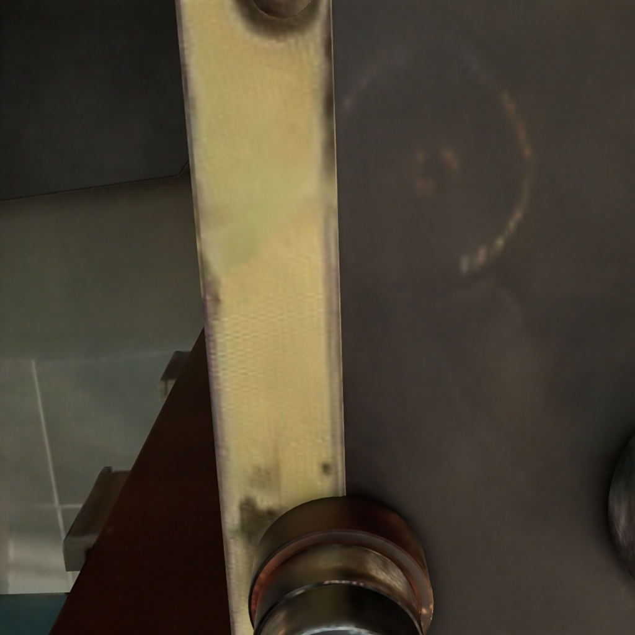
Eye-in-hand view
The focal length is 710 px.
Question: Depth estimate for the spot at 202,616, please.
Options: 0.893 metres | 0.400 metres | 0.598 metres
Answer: 0.400 metres

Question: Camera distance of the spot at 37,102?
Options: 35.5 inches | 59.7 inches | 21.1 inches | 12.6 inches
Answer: 35.5 inches

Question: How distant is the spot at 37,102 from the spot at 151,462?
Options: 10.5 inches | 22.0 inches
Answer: 22.0 inches

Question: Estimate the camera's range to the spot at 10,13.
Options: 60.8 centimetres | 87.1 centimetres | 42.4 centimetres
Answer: 87.1 centimetres

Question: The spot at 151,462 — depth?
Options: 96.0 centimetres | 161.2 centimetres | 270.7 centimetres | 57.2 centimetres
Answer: 57.2 centimetres

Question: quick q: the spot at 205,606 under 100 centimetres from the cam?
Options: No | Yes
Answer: Yes

